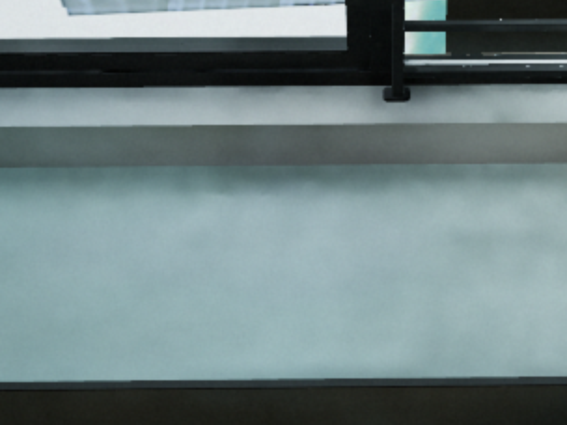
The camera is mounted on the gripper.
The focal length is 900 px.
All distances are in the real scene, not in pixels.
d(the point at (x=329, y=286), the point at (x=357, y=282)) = 0.06 metres
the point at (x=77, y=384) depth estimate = 1.77 metres
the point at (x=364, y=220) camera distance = 1.99 metres
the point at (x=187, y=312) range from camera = 1.86 metres
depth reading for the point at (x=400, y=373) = 1.71 metres
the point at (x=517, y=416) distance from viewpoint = 1.75 metres
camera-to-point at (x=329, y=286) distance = 1.87 metres
